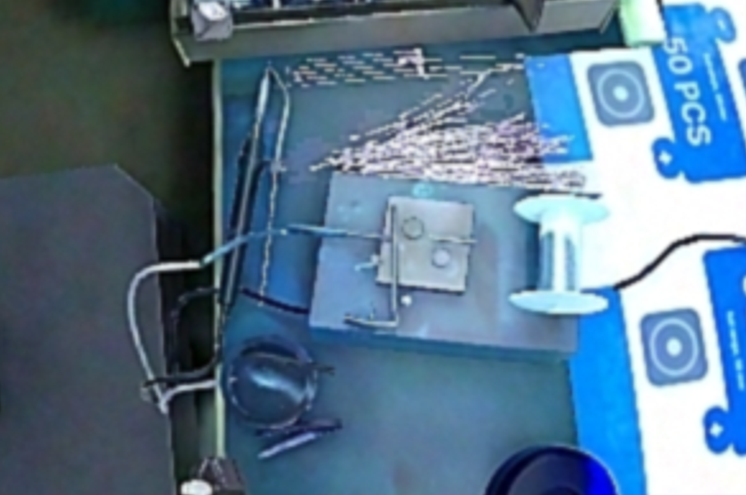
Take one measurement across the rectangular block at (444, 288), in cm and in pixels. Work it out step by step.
True size: about 13.2 cm
Edges: (440, 354), (453, 181)
Size in pixels = sqrt((453 - 440)^2 + (354 - 181)^2) = 173 px
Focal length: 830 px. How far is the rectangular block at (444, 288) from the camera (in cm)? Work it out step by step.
Depth = focal length * true size / size in pixels = 830 * 13.2 / 173 = 63.3 cm
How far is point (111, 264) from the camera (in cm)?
123.0
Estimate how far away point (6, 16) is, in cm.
170.7
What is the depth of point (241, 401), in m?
0.65
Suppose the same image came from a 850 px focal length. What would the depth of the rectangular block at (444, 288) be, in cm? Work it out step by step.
Depth = focal length * true size / size in pixels = 850 * 13.2 / 173 = 64.9 cm
